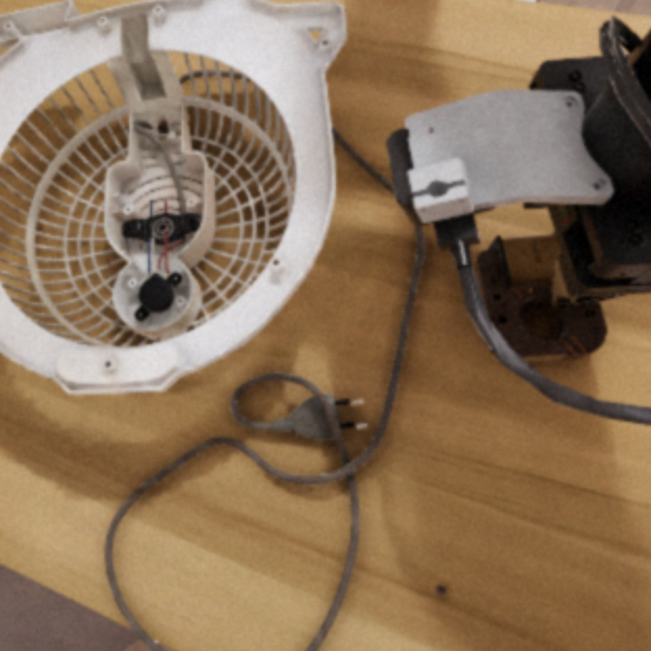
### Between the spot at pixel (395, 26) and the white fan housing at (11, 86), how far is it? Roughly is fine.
Straight-line distance, the white fan housing at (11, 86) to the spot at pixel (395, 26): 29 cm.

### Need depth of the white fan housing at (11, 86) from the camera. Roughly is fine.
The scene depth at the white fan housing at (11, 86) is 39 cm.

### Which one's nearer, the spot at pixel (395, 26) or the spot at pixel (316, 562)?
Of the spot at pixel (395, 26) and the spot at pixel (316, 562), the one in front from the camera's view is the spot at pixel (316, 562).

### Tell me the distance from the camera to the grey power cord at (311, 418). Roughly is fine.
The camera's distance to the grey power cord at (311, 418) comes out to 41 cm.

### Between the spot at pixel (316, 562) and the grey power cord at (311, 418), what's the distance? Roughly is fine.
Between the spot at pixel (316, 562) and the grey power cord at (311, 418), the distance is 8 cm.

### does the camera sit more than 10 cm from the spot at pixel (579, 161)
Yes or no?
Yes

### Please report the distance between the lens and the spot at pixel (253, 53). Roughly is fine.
Seen from the camera, the spot at pixel (253, 53) lies at a depth of 38 cm.

